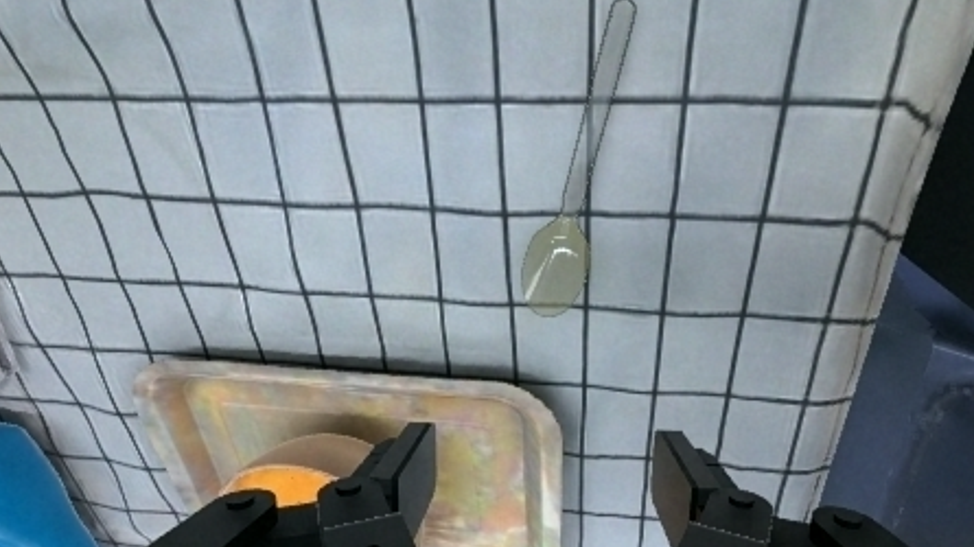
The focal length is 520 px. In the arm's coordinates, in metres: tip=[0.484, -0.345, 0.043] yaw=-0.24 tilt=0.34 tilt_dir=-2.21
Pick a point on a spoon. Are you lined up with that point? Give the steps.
Spoon: at (570, 252)
Going straight down, the gripper lands at: (582, 286)
Error right in the image ≈ -0.006 m
Error up in the image ≈ 0.018 m
Image right, in the arm's axes = (cos(yaw), sin(yaw)) = (cos(-0.24), sin(-0.24)) = (0.971, -0.238)
Image up, in the arm's axes = (-sin(yaw), cos(yaw)) = (0.238, 0.971)
Move = error right × image right + error up × image up = -0.006 × (0.971, -0.238) + 0.018 × (0.238, 0.971) = (-0.002, 0.019) m
Target = tip + move = (0.484, -0.345) + (-0.002, 0.019) = (0.482, -0.326) m
Distance to move = √((-0.002)² + 0.019²) = 0.019 m
Lined up (within 0.02 m)? 0.019 < 0.02, so yes
